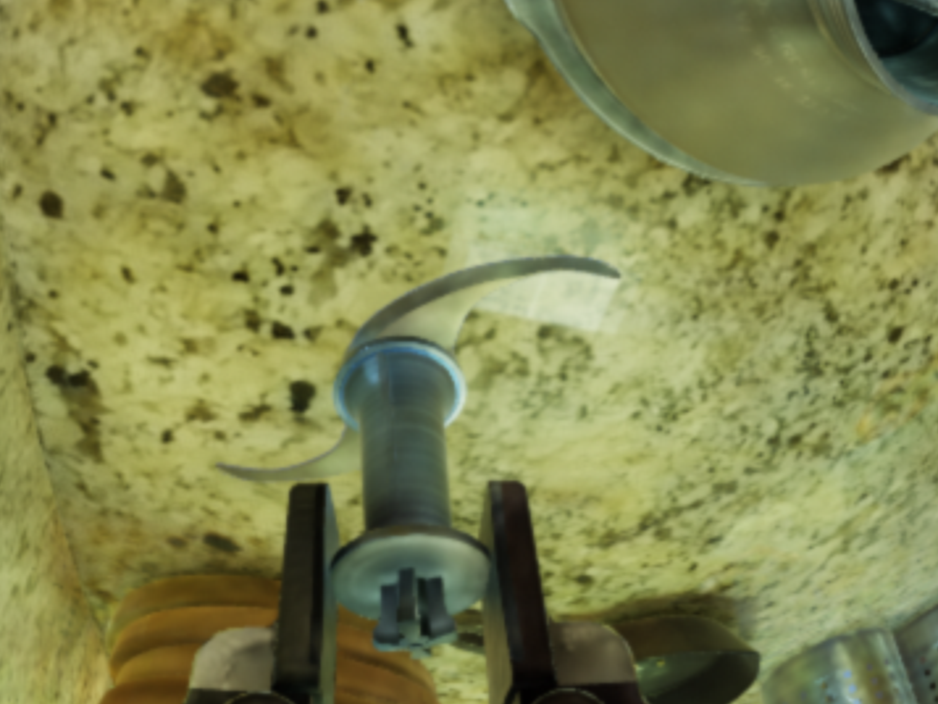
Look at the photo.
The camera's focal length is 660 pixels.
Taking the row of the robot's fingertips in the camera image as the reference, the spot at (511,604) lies below it.
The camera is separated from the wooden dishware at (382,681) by 0.283m.
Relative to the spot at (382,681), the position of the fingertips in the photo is higher.
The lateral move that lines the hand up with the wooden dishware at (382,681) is 0.009m left.
